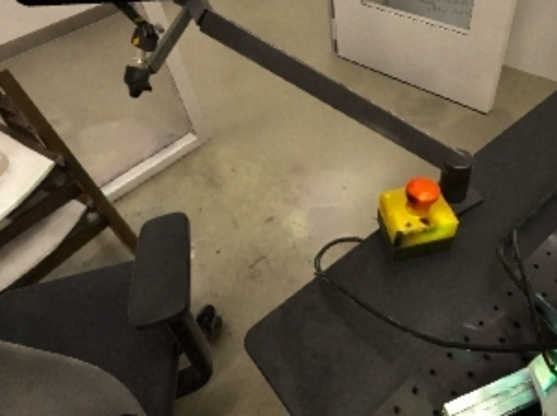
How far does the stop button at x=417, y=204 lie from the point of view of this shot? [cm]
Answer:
Along the camera's viewing axis, the stop button at x=417, y=204 is 47.5 centimeters out.
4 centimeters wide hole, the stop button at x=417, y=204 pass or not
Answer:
no
